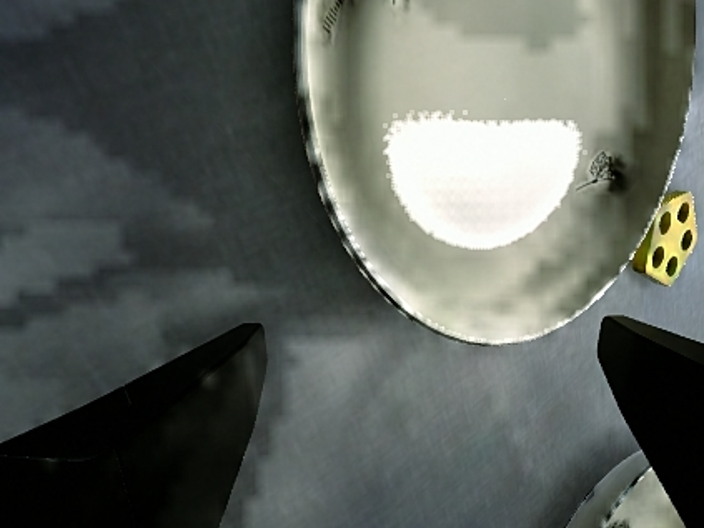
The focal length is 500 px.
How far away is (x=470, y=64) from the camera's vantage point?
16.8 cm

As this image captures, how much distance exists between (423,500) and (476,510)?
3.9 centimetres

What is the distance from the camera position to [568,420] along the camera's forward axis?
25.8 cm

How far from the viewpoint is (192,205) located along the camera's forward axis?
0.460 ft

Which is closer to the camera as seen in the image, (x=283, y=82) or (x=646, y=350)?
(x=646, y=350)

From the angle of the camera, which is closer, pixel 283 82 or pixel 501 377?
pixel 283 82

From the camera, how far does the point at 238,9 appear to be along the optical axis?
0.446 ft

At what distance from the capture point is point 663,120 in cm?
20.4

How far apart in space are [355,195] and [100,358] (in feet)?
0.265

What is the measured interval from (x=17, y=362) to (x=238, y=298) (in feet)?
0.178

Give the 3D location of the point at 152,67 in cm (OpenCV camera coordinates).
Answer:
(-4.8, -4.8, 12.9)

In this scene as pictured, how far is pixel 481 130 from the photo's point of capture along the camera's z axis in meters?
0.177

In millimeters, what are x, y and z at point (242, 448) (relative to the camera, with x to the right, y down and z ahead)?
(-20, 34, 94)

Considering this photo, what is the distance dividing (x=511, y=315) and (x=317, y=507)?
10.1cm

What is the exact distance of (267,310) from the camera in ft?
0.517

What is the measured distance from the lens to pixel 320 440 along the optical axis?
0.178m

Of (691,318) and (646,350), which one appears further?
(691,318)
